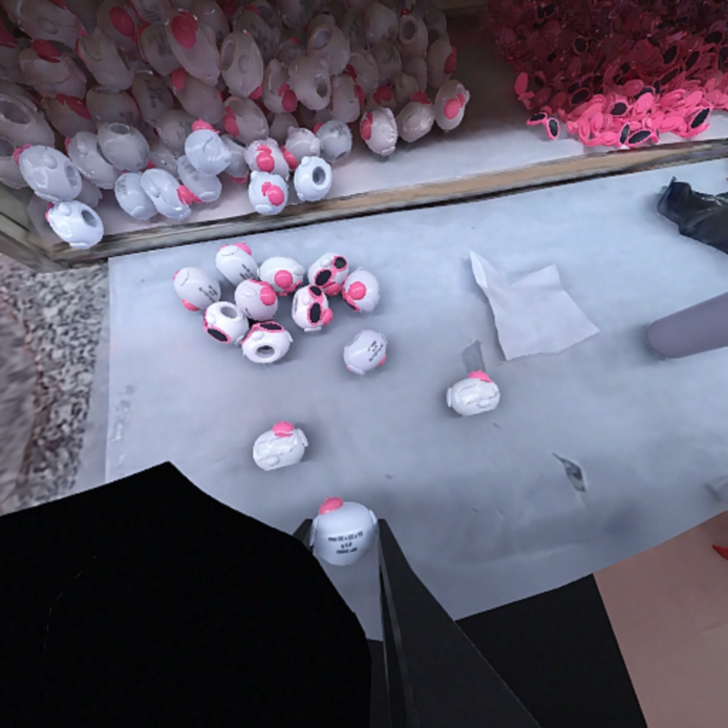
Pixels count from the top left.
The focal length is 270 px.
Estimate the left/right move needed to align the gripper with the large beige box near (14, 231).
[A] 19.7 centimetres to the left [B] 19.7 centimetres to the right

A

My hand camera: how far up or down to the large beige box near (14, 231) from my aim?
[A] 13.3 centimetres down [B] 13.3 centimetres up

B

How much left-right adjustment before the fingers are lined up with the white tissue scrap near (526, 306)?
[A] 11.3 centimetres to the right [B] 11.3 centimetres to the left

A

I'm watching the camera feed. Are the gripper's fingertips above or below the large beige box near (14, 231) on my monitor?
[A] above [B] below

B

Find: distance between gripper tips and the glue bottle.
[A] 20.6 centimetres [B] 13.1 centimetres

A

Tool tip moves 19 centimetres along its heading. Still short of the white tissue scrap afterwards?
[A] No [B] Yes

A

